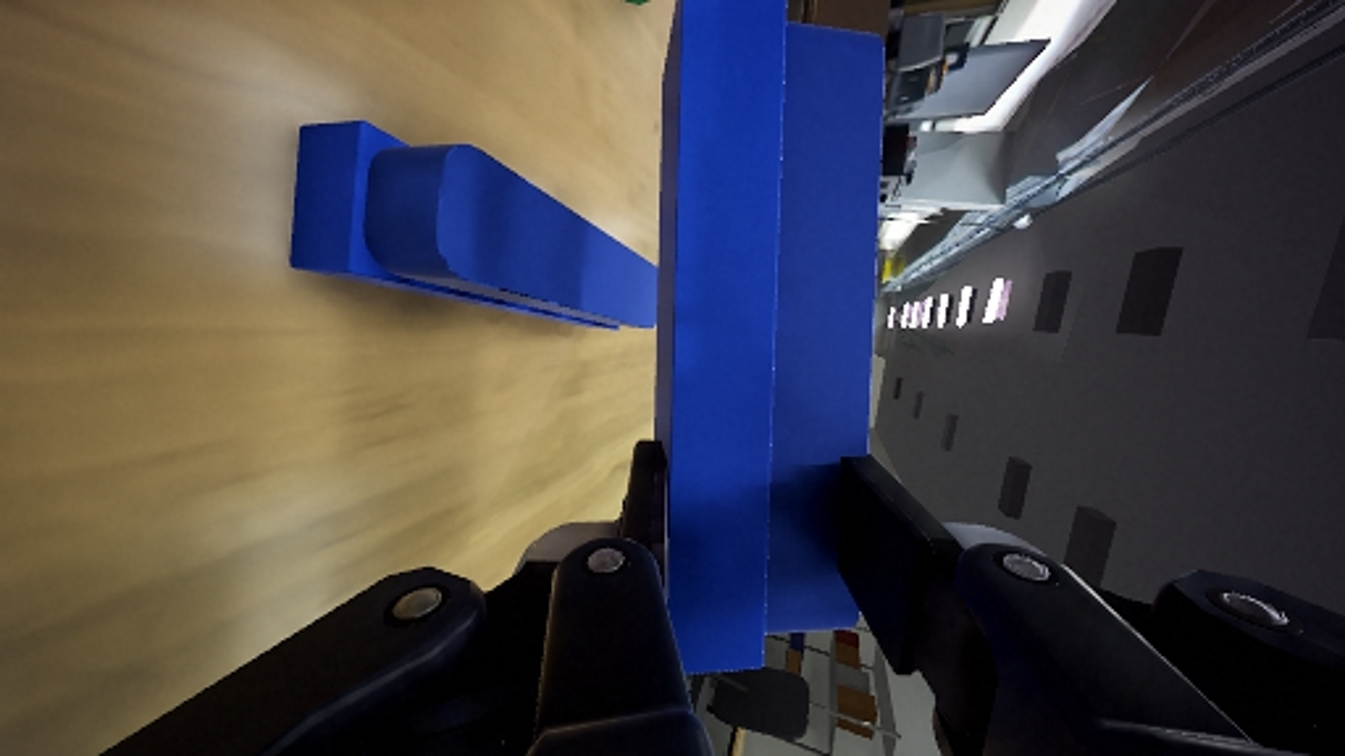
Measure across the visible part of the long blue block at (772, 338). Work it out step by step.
Actual size ≈ 4.3 cm
Edge pixels: (656, 334), (871, 342)
Size in the image = √((871 − 656)² + (342 − 334)²) = 215 px
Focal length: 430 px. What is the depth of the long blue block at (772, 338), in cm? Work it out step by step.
Distance = focal length × actual size ÷ size in the image = 430 × 4.3 ÷ 215 = 8.6 cm
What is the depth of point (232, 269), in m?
0.085
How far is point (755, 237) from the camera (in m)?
0.077
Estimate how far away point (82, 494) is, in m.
0.071
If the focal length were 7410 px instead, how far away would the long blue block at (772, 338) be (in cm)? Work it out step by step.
Distance = focal length × actual size ÷ size in the image = 7410 × 4.3 ÷ 215 = 148.2 cm
